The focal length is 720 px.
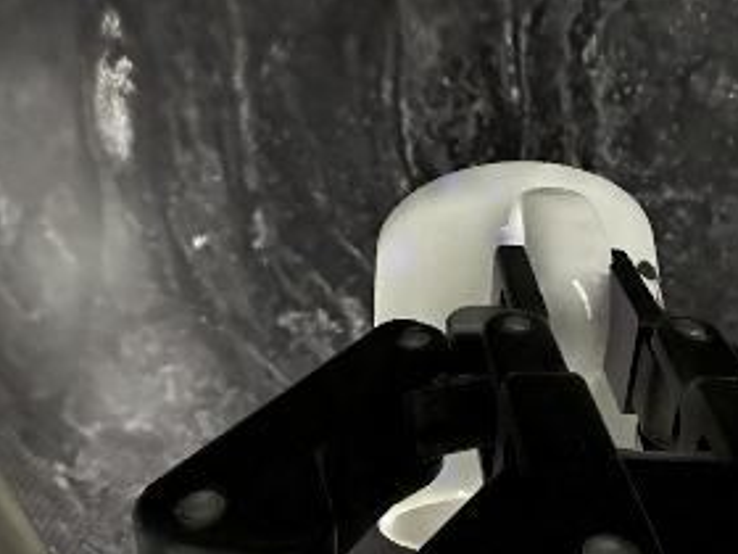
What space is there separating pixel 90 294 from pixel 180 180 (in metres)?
0.069

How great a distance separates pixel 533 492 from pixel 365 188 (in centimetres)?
21.5

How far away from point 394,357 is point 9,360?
280mm

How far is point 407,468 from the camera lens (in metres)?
0.127

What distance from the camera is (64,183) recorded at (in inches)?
11.77

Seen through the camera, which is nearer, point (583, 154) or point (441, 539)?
point (441, 539)

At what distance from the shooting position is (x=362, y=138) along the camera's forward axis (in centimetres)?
28.0

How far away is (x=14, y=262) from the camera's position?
1.040ft

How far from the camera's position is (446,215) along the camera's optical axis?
8.78 inches

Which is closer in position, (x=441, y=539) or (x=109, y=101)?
(x=441, y=539)

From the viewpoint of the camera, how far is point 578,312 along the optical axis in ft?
0.498

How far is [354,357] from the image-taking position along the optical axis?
0.116 m

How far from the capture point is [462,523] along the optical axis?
0.087 m

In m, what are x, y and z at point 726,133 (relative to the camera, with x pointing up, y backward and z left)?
(0.055, -0.267, -0.138)

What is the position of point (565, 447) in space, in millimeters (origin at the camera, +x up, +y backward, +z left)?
(-21, -89, -24)

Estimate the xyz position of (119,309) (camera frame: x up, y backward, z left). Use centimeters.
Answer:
(-1.4, -32.3, 10.8)

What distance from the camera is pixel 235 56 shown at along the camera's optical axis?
271 millimetres

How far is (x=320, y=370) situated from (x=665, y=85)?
0.209 metres

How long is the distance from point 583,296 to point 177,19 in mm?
191

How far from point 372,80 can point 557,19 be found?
0.234 ft
